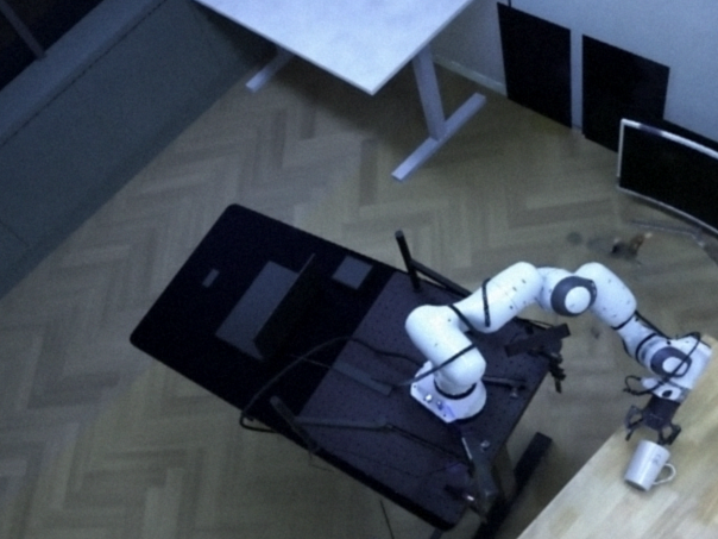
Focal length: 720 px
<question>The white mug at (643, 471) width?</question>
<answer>about 0.4 ft</answer>
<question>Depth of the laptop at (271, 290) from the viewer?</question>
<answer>about 8.5 ft</answer>
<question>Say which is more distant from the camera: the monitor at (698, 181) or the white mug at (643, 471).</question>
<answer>the monitor</answer>
